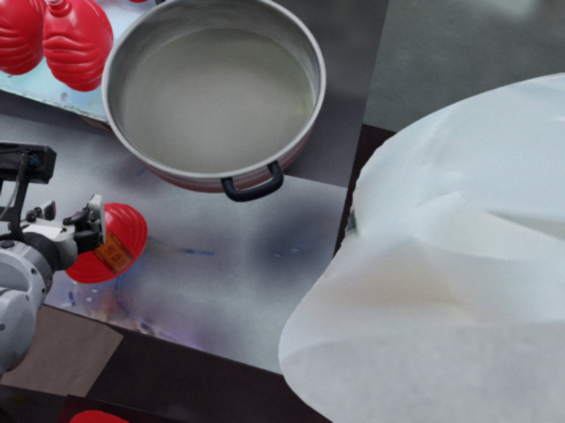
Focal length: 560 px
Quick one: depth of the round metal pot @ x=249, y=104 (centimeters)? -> 84.9
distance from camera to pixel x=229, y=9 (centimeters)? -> 86.9
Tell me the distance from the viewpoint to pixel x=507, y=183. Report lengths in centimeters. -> 76.8
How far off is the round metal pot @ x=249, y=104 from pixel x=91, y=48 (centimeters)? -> 24.0
